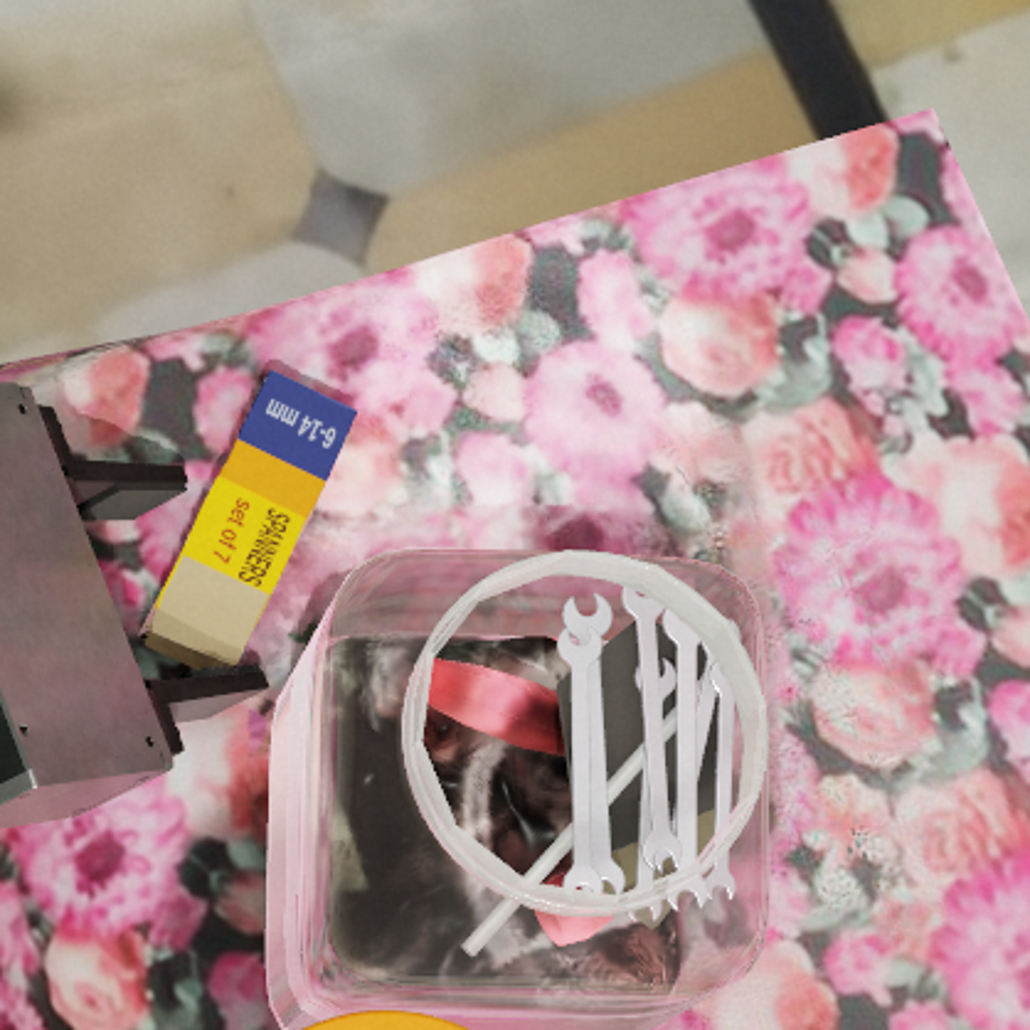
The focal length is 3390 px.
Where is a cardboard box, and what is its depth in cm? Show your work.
Pixel: (235, 585)
Edges: (180, 662), (315, 392)
Span in pixels = √((315 - 180)² + (662 - 392)²) = 302 px
Physical span ≈ 11.2 cm
Depth = focal length · physical span / span in pixels = 3390 · 11.2 / 302 = 125.7 cm
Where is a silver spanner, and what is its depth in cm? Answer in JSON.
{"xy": [688, 740], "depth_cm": 107.2}
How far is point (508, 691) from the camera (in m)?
1.114
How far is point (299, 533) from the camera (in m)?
1.236
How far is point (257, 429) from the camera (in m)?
1.243
